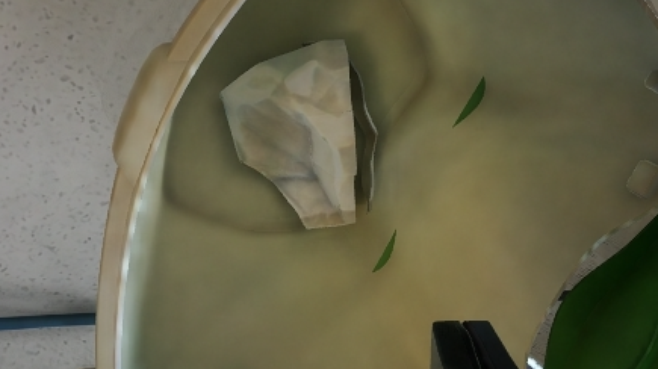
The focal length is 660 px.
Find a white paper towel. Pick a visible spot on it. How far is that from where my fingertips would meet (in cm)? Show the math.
Where the fingertips would meet: at (458, 355), depth ≈ 16.7 cm
White paper towel: at (283, 103), depth ≈ 39.5 cm
Ahead = object depth − fingertip depth = 39.5 − 16.7 = 22.8 cm
Right of the fingertips ≈ -7.1 cm
Down from the fingertips ≈ -10.0 cm
Distance = √(ahead² + right² + down²) = √(22.8² + (-7.1)² + (-10.0)²) = 25.9 cm
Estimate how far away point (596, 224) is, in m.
0.280
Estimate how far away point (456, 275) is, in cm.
34.9
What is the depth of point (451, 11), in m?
0.381
